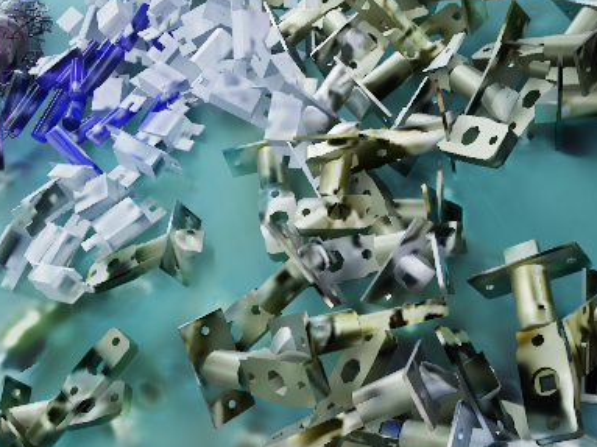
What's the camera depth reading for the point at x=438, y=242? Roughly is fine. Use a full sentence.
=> The point at x=438, y=242 is at a depth of 13 inches.
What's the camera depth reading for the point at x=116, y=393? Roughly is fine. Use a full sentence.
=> The point at x=116, y=393 is at a depth of 17 inches.
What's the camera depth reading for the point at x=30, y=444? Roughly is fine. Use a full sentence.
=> The point at x=30, y=444 is at a depth of 16 inches.
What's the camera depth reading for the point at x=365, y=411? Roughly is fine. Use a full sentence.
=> The point at x=365, y=411 is at a depth of 12 inches.
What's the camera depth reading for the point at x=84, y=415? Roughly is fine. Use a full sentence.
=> The point at x=84, y=415 is at a depth of 17 inches.
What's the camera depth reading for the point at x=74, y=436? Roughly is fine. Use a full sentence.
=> The point at x=74, y=436 is at a depth of 17 inches.
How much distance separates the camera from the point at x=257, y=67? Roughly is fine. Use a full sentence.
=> The range from the camera to the point at x=257, y=67 is 19 inches.
